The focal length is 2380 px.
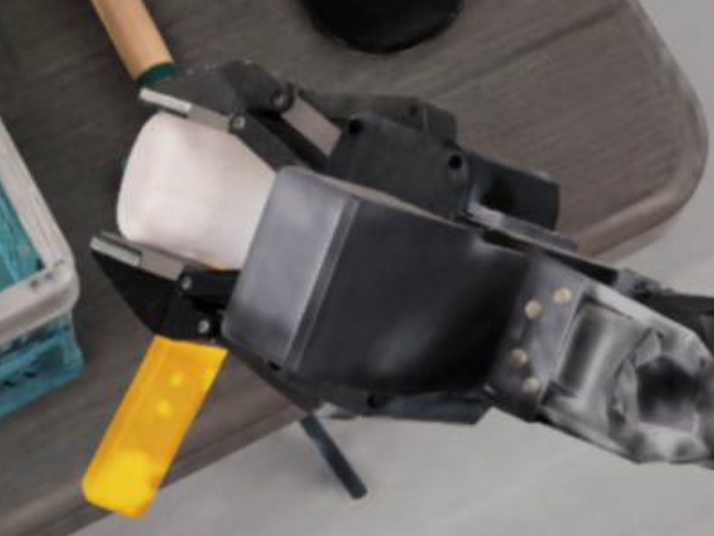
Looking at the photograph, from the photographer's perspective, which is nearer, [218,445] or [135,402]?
[135,402]

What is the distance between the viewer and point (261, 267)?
0.56 metres

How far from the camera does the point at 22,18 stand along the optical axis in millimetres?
1031

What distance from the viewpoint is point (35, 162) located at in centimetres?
101.3

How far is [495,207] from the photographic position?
66.7 centimetres

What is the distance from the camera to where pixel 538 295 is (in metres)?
0.60

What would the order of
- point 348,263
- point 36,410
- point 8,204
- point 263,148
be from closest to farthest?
point 348,263 → point 263,148 → point 8,204 → point 36,410

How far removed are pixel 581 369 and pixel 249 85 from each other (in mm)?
168

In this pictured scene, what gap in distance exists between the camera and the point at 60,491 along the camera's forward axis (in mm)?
975

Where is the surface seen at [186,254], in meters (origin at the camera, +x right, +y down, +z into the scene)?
(-0.053, -0.004, 0.742)

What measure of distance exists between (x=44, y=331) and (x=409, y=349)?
1.181 ft

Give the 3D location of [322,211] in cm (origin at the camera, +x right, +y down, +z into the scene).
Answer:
(-0.8, -1.3, 55.5)

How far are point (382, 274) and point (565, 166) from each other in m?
0.48

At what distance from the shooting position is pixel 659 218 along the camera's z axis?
102.7 cm

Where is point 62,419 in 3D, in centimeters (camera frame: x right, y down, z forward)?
(-12.2, 6.3, 98.3)

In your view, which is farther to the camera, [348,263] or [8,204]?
[8,204]

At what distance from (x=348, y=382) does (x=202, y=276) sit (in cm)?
15.6

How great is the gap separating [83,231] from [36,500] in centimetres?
11.7

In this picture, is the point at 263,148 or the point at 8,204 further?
the point at 8,204

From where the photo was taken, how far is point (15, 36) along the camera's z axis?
1.03 meters

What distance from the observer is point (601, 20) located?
1.05 metres

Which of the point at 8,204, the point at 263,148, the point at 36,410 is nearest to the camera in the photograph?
the point at 263,148

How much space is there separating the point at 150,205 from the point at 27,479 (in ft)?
0.92
